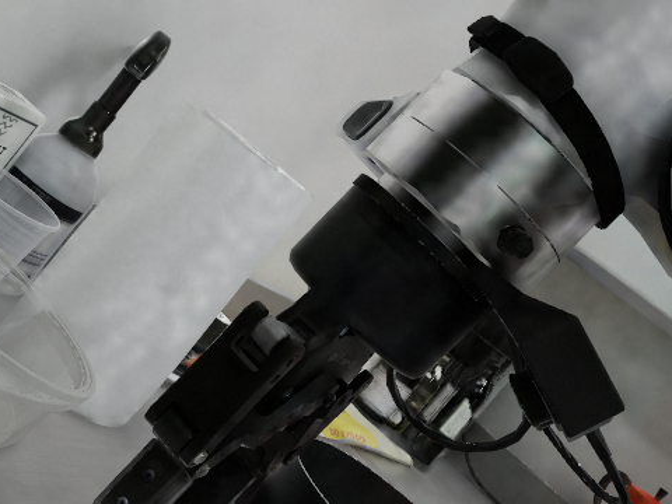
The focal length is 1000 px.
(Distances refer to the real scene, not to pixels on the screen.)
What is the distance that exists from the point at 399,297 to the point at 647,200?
0.333ft

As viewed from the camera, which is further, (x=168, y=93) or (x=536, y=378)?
(x=168, y=93)

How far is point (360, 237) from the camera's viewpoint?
37.7 cm

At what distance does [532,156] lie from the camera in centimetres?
36.5

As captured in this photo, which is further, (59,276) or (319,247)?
(59,276)

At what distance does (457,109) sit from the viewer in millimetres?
374

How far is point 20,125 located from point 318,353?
0.656 meters

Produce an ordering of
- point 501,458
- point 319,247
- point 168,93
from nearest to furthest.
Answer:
point 319,247 → point 168,93 → point 501,458

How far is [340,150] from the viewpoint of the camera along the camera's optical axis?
61.32 inches

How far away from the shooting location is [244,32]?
121.9 centimetres

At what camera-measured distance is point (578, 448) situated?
2037mm

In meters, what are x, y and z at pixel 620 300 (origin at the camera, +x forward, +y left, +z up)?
(2.078, -0.587, -0.100)

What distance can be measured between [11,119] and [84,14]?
163 mm

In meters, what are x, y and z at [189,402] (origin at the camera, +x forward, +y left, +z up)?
(0.346, 0.051, -0.053)

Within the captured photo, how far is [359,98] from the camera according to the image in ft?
4.926

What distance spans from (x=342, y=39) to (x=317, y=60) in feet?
0.157

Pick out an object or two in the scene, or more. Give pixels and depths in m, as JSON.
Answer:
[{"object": "white paper towel roll", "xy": [153, 303], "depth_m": 0.854}]

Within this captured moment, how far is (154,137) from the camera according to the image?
822 millimetres
